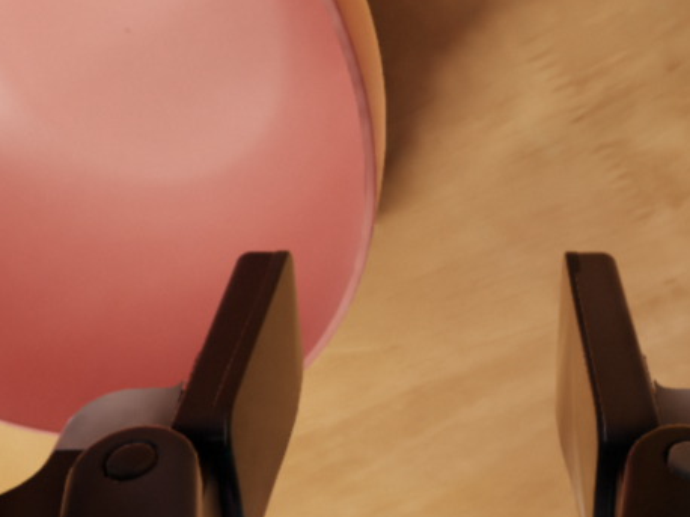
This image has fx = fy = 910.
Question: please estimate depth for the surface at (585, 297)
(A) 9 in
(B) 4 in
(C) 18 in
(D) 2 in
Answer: B

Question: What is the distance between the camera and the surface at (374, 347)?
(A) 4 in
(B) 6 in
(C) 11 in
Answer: C

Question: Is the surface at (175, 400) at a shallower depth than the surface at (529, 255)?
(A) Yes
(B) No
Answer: A

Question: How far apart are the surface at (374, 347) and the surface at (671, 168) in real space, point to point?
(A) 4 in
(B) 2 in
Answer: A

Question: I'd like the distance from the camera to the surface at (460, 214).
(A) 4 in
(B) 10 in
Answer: B

